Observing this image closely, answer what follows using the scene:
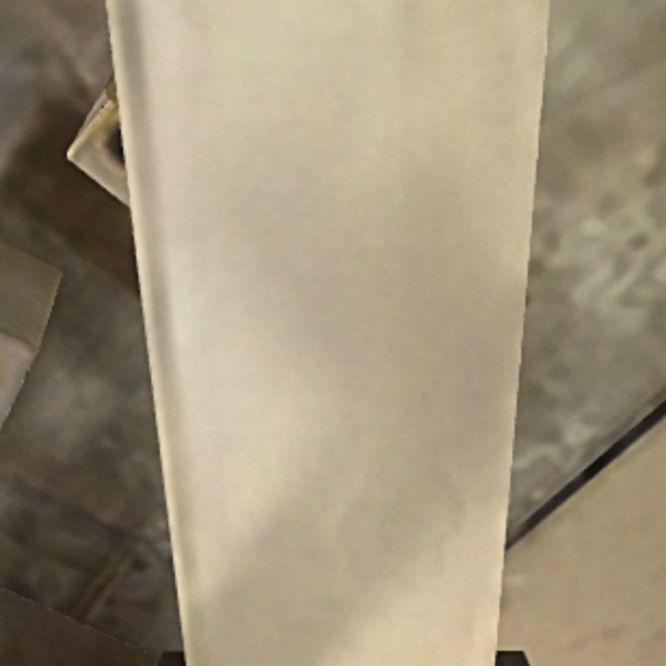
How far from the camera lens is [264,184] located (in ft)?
0.443

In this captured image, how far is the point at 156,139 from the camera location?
0.435 ft

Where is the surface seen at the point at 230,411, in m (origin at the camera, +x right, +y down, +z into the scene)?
(-0.012, 0.009, 0.151)

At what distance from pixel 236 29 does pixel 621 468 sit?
8.08 inches

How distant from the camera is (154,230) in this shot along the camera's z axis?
0.138 metres

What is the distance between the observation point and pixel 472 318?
143 millimetres

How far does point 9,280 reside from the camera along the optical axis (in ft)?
0.903

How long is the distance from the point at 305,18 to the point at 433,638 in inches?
3.43

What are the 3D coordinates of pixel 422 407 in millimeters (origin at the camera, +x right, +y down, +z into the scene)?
(11, 9, 150)

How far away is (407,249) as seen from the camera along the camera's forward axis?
0.139 metres

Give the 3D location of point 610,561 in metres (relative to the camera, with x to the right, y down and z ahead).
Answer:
(0.070, 0.058, 0.319)

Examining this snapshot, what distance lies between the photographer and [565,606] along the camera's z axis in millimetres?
327

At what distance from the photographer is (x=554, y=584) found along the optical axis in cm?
32.3

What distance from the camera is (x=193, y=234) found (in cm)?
13.8
